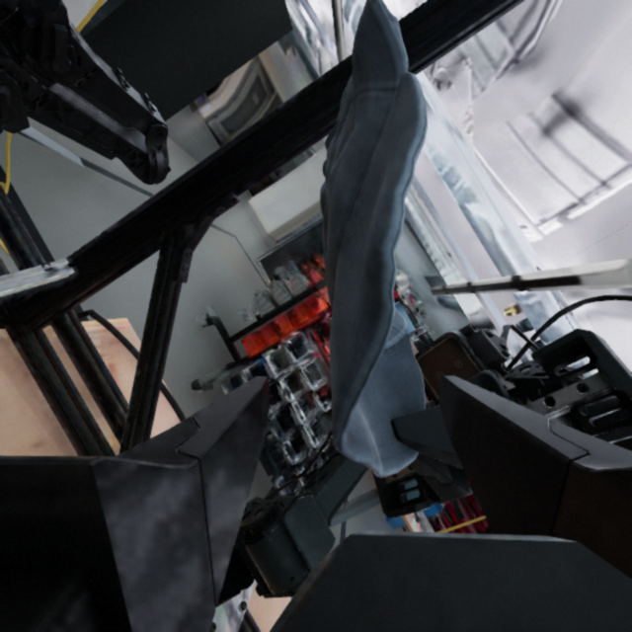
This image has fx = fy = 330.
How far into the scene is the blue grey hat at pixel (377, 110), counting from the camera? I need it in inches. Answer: 5.3 inches
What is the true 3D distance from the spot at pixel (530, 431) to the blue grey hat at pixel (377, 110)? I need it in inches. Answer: 5.1 inches
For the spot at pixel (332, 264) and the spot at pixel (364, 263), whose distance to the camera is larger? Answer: The spot at pixel (332, 264)
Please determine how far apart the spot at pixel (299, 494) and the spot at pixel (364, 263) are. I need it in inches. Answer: 14.5 inches
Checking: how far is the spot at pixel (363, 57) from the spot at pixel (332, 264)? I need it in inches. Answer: 3.6 inches
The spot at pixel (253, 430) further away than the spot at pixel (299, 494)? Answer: Nope
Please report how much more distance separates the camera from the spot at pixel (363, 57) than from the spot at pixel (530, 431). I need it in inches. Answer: 3.1 inches
